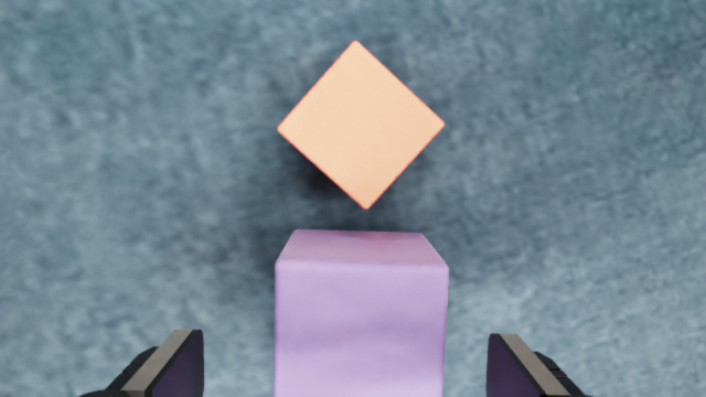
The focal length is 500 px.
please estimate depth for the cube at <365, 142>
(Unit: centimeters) 15.4 cm
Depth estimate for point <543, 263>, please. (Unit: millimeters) 195 mm
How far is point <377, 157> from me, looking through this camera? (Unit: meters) 0.155 m
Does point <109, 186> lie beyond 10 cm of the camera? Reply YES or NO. YES
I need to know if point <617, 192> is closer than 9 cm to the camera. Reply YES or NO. NO
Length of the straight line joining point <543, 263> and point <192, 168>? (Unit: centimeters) 14.0 cm
